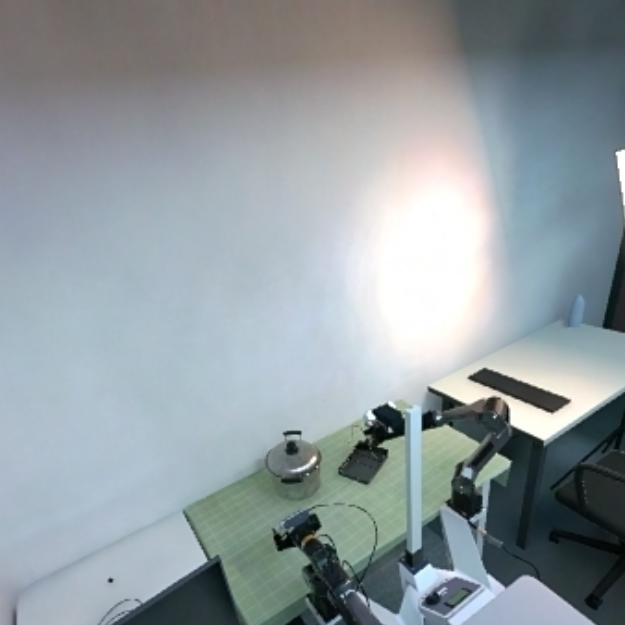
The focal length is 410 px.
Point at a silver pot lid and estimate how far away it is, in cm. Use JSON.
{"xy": [278, 463], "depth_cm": 156.8}
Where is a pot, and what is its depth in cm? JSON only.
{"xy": [289, 489], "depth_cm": 156.3}
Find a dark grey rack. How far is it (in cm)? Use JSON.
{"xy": [355, 465], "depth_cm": 171.8}
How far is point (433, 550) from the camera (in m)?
2.143
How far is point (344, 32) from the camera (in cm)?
135.5
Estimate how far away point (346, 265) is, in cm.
166.5
